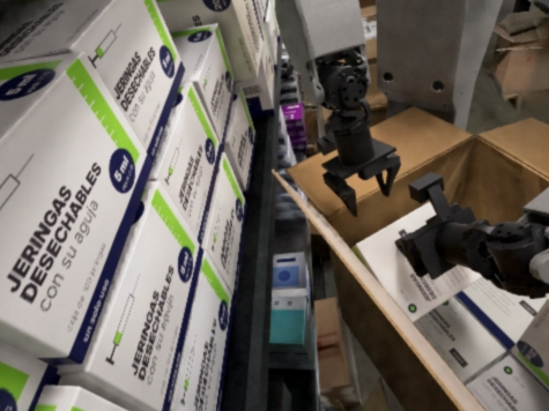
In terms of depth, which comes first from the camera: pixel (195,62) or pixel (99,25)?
Pixel (99,25)

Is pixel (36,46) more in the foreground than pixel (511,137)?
Yes

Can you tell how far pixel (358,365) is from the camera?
~67.2 in

